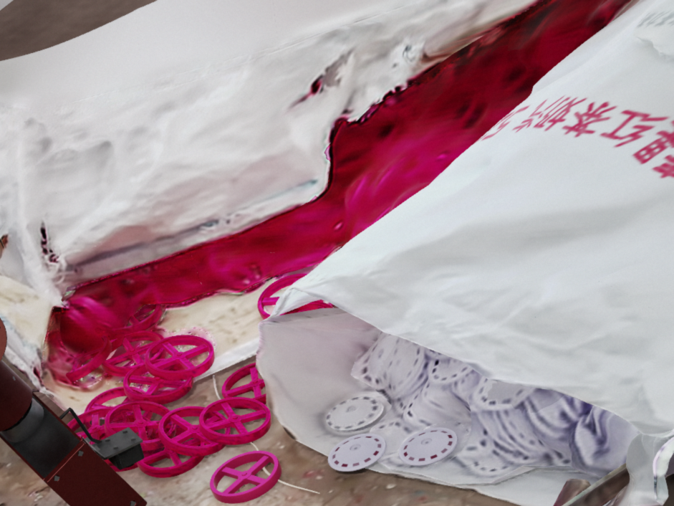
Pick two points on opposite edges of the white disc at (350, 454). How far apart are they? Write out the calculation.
Actual span ≈ 5.3 cm
Edges: (328, 462), (386, 442)
Span in the image = √((386 - 328)² + (462 - 442)²) = 61 px
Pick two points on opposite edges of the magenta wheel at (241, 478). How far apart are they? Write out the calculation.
Actual span ≈ 6.4 cm
Edges: (212, 491), (279, 462)
Span in the image = √((279 - 212)² + (491 - 462)²) = 73 px
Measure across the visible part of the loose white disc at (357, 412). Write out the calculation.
Actual span ≈ 5.2 cm
Edges: (326, 422), (383, 404)
Span in the image = √((383 - 326)² + (422 - 404)²) = 60 px
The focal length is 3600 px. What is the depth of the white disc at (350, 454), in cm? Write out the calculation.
Distance from the camera = focal length · actual span / span in the image = 3600 · 5.3 / 61 = 312.8 cm
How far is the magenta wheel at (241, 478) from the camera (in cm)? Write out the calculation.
Distance from the camera = focal length · actual span / span in the image = 3600 · 6.4 / 73 = 315.6 cm
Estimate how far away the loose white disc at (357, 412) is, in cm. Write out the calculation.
Distance from the camera = focal length · actual span / span in the image = 3600 · 5.2 / 60 = 312.0 cm
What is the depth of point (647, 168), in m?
3.046
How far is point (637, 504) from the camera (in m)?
2.873
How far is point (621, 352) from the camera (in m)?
2.925
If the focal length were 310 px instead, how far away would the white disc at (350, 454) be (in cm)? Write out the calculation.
Distance from the camera = focal length · actual span / span in the image = 310 · 5.3 / 61 = 26.9 cm
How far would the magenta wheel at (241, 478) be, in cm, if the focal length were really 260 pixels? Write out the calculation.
Distance from the camera = focal length · actual span / span in the image = 260 · 6.4 / 73 = 22.8 cm
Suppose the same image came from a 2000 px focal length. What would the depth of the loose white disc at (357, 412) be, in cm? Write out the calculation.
Distance from the camera = focal length · actual span / span in the image = 2000 · 5.2 / 60 = 173.3 cm
